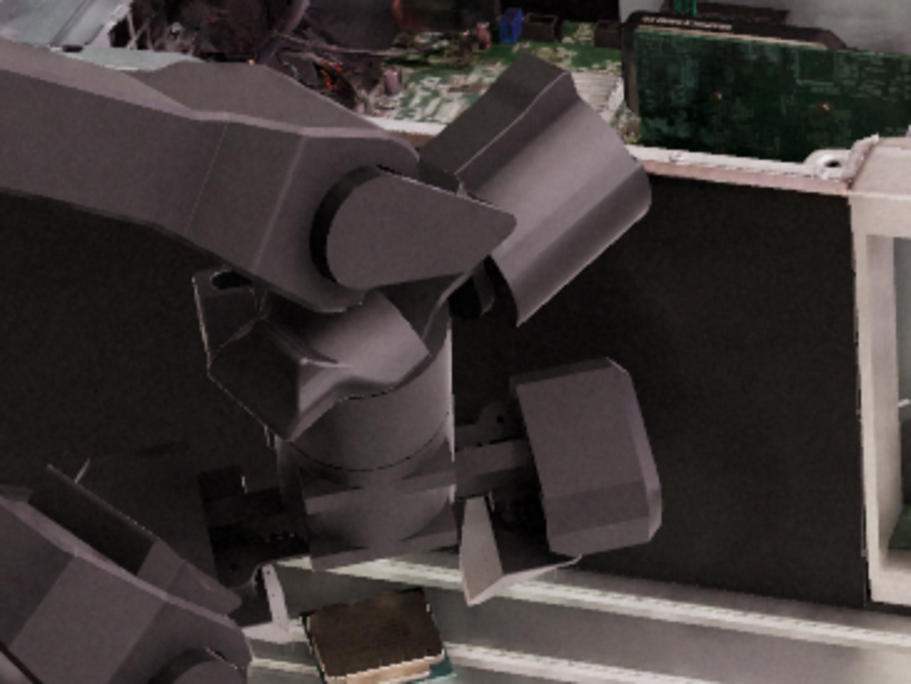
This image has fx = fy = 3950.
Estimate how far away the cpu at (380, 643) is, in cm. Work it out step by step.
True size ≈ 4.5 cm
Edge pixels: (315, 658), (439, 630)
Size in the image = √((439 - 315)² + (658 - 630)²) = 127 px
Depth = focal length · true size / size in the image = 3950 · 4.5 / 127 = 140.0 cm
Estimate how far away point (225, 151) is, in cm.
111.5
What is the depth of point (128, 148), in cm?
109.1
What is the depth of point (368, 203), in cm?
113.7
